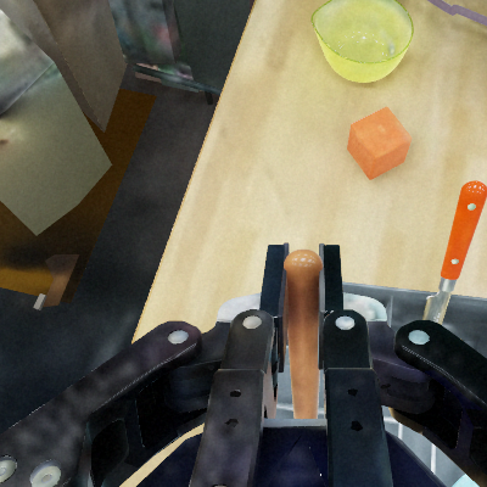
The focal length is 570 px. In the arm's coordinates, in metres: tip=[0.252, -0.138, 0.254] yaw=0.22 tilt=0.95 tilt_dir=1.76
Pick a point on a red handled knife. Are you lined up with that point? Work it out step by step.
Red handled knife: at (479, 192)
Going straight down, the gripper lands at: (297, 405)
Error right in the picture ~ 0.117 m
Error up in the picture ~ 0.110 m
Picture right, in the arm's axes = (cos(yaw), sin(yaw)) = (cos(0.22), sin(0.22)) = (0.976, 0.218)
Picture up, in the arm's axes = (-sin(yaw), cos(yaw)) = (-0.218, 0.976)
Move = error right * picture right + error up * picture up = 0.117 * (0.976, 0.218) + 0.110 * (-0.218, 0.976) = (0.090, 0.133) m
Target = tip + move = (0.252, -0.138) + (0.090, 0.133) = (0.342, -0.005) m
Distance to move = sqrt(0.090**2 + 0.133**2) = 0.161 m
Lined up (within 0.02 m)? 0.161 >= 0.02, so no
